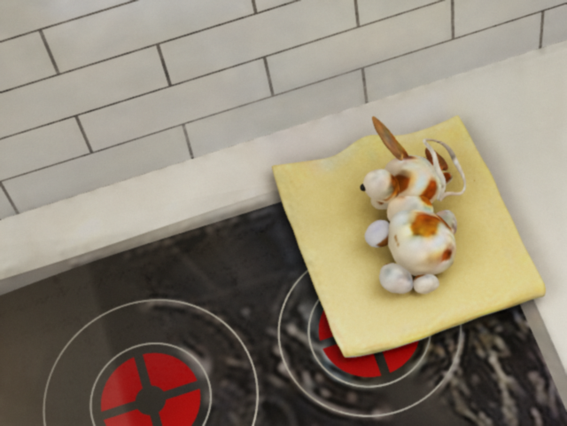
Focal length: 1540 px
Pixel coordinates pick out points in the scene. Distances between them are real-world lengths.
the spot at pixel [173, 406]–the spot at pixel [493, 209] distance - 18.9 centimetres.
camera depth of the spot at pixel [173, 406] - 75.6 centimetres.
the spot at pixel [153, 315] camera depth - 78.0 centimetres.
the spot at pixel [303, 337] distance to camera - 76.6 centimetres.
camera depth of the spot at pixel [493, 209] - 78.0 centimetres.
